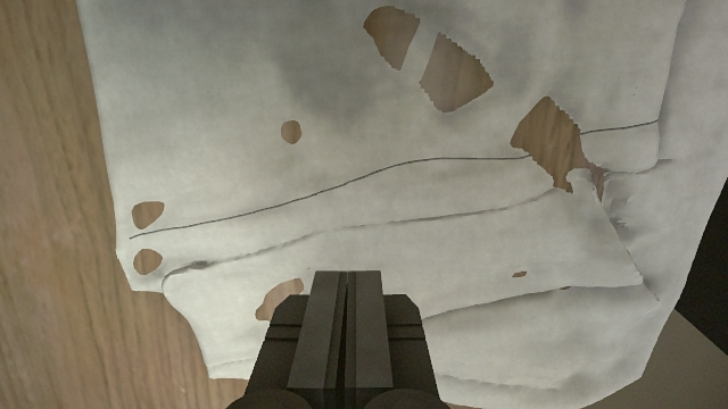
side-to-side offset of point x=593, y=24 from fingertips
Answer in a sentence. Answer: The off-center distance of point x=593, y=24 from the gripper centerline is 69 mm right.
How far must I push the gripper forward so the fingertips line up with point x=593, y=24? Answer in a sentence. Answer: The axial distance from the jaws to point x=593, y=24 is 61 mm.
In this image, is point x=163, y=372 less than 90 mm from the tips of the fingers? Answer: no
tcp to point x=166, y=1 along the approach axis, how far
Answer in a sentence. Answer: The forward distance from the fingertips along the gripper's pointing direction to point x=166, y=1 is 66 mm.
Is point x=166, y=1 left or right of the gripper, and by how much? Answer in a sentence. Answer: Centering the tool tip on point x=166, y=1 calls for a sideways translation of 54 mm left.
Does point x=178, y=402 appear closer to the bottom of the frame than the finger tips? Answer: Yes.
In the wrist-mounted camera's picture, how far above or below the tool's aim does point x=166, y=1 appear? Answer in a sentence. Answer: Aligning the fingers with point x=166, y=1, as seen in the wrist camera, takes a vertical move of 66 mm up.
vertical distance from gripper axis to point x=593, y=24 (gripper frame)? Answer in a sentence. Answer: In the gripper frame, the vertical correction needed to align with point x=593, y=24 is 60 mm up.
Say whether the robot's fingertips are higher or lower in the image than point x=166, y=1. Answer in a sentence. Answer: The robot's fingertips are lower in the image.
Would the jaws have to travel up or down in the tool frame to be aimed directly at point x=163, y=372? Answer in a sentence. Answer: In the gripper's frame, pointing straight at point x=163, y=372 requires the gripper to move down.
